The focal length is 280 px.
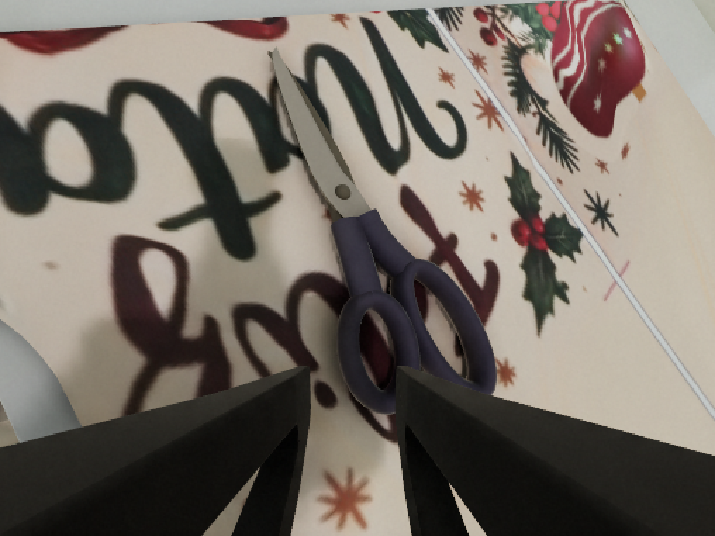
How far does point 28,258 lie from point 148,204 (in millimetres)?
40

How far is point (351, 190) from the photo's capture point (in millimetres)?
134

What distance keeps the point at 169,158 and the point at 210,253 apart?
0.046m

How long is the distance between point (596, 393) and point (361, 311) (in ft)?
0.549

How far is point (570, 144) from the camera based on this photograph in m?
0.231

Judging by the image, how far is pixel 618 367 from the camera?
0.184 metres

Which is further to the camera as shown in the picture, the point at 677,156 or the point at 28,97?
the point at 677,156

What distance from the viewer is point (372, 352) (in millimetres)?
129

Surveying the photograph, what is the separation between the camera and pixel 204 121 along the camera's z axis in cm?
12.9

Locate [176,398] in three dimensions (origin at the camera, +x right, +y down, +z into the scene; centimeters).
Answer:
(-6.6, 4.7, 10.0)

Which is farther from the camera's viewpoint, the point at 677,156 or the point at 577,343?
the point at 677,156

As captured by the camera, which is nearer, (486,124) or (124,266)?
(124,266)

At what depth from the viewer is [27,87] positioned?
108mm

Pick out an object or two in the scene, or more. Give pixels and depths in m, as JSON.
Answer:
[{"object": "purple handled scissors", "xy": [400, 314], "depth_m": 0.120}]

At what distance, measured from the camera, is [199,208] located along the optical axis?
11.8cm

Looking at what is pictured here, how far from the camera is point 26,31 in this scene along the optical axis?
11.2 centimetres

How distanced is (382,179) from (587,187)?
18.6cm

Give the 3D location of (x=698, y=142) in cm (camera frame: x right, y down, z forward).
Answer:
(40.4, -14.9, 32.7)
